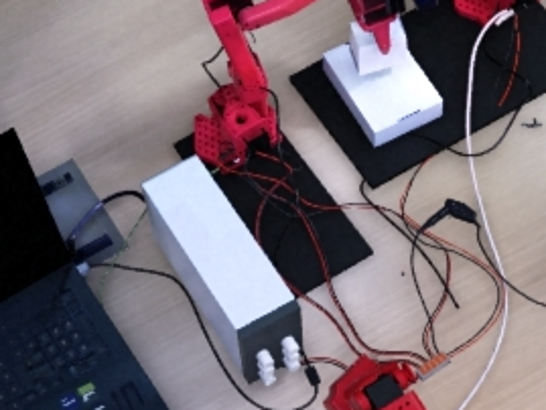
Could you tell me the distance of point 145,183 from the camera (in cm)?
159.0

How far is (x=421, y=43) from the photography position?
1814 mm

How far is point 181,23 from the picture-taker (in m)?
1.861

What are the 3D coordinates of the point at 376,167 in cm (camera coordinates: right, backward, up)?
(12.3, -173.1, 4.5)

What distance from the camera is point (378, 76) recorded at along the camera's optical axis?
5.754 ft

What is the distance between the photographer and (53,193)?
1.746 metres

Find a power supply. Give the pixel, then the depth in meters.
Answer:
[210,277], 1.530 meters

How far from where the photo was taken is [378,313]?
164.9cm

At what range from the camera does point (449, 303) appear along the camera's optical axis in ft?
5.415

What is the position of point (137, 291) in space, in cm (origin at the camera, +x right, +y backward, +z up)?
(-15.9, -167.8, -10.1)

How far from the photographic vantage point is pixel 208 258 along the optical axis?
5.054 feet
